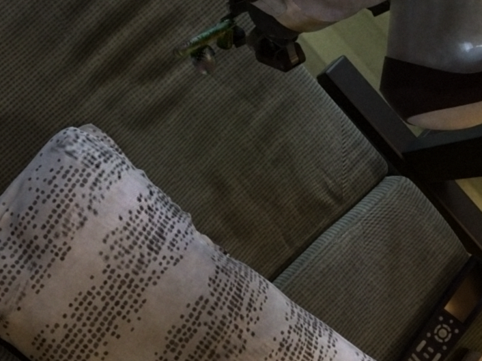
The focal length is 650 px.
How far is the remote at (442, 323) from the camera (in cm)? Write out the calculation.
Physical size: about 5.9 cm
Edges: (428, 313), (461, 337)
Size in pixels = sqrt((461 - 428)^2 + (337 - 313)^2) = 41 px
Distance from the camera = focal length * physical size / size in pixels = 650 * 5.9 / 41 = 93.5 cm
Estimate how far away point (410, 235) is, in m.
0.987
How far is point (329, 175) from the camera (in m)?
1.004
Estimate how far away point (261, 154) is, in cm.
98.4
